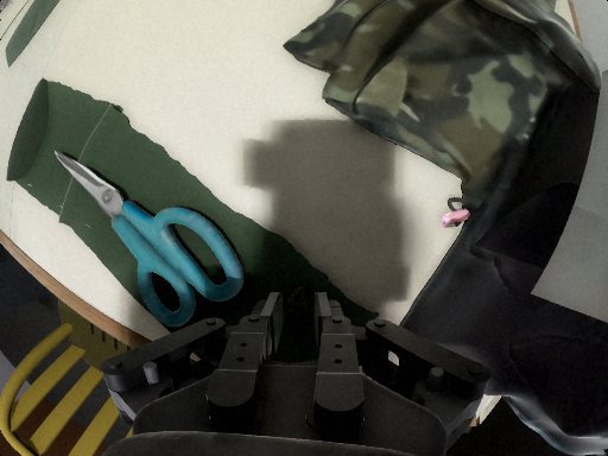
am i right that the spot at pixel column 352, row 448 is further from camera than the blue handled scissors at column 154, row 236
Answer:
no
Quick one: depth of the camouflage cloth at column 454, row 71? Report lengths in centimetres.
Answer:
~12.8 centimetres
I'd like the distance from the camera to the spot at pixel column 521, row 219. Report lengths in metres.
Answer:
~0.129 metres
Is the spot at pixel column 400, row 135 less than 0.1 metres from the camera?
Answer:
no
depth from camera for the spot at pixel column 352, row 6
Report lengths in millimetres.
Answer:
~124 millimetres
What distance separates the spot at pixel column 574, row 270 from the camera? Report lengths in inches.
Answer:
~2.6 inches
